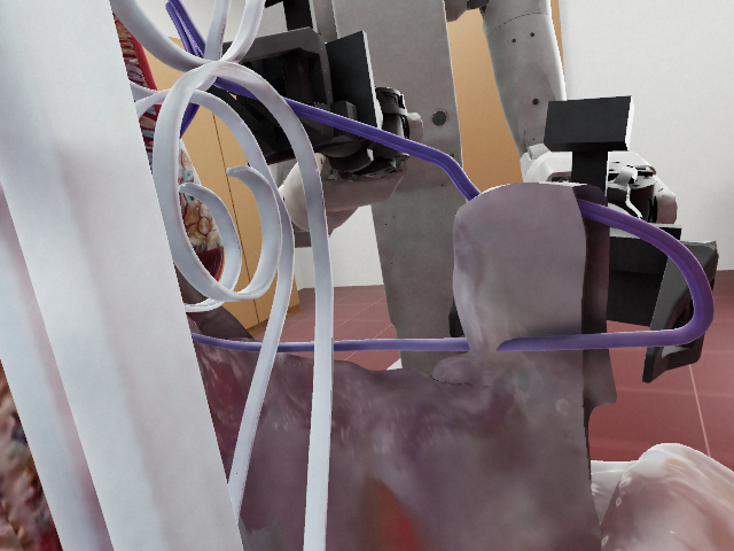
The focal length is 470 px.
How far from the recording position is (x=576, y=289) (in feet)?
0.554

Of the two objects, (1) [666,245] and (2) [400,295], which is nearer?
(1) [666,245]

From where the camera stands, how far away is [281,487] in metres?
0.339

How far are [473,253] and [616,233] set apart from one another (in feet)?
0.449

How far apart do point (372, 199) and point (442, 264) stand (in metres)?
0.430

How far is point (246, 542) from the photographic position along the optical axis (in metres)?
0.377

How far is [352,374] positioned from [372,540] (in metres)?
0.102

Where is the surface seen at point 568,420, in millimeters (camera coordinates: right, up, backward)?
(89, -64, -210)

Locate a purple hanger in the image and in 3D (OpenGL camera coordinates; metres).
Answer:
(632, 340), at (0.092, -0.022, -0.164)

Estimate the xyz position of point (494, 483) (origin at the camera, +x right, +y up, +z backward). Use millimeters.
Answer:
(67, -109, -248)

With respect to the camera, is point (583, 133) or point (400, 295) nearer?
point (583, 133)

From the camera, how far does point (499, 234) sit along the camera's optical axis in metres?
0.171

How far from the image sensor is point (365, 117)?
0.303 m

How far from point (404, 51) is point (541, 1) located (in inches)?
9.99

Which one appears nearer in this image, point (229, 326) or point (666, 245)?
point (666, 245)

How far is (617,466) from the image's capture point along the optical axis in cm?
47.8

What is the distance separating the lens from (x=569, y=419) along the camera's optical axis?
0.209 m

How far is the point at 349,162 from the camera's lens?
0.378m
